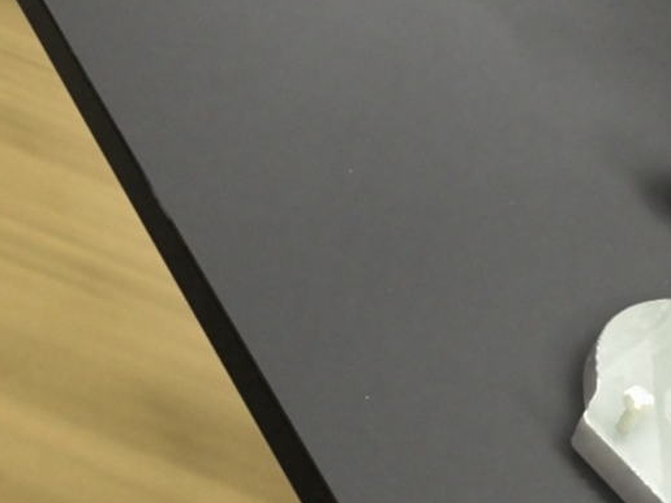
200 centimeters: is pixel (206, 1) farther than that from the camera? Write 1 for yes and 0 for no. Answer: 0
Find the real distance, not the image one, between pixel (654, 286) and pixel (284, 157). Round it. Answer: 23 centimeters.
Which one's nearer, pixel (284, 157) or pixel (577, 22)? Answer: Pixel (284, 157).
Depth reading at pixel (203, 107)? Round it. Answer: 89 centimeters.
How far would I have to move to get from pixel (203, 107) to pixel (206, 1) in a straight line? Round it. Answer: 12 centimeters.
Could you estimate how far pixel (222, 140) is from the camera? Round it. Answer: 87 centimeters.
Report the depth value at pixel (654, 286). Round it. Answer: 87 centimeters.
